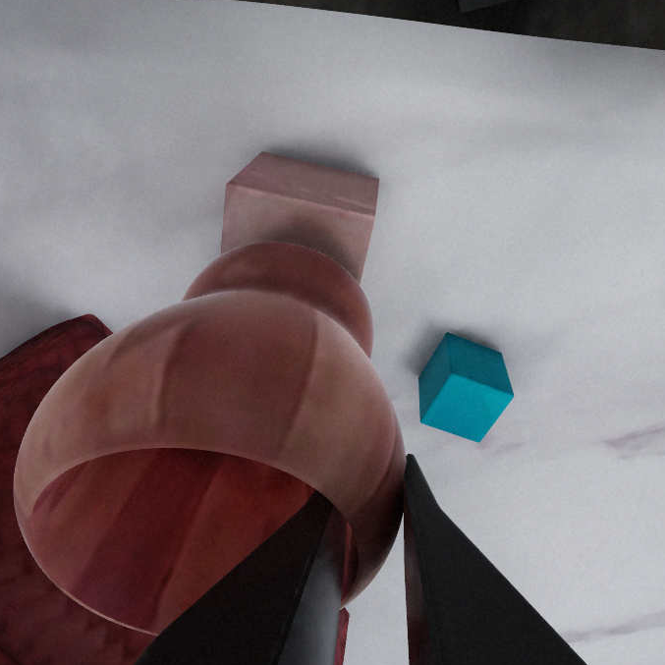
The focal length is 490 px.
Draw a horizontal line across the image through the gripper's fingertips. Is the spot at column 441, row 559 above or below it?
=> below
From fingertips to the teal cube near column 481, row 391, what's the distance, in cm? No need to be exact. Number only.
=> 14
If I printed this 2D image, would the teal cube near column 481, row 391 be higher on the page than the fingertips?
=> yes
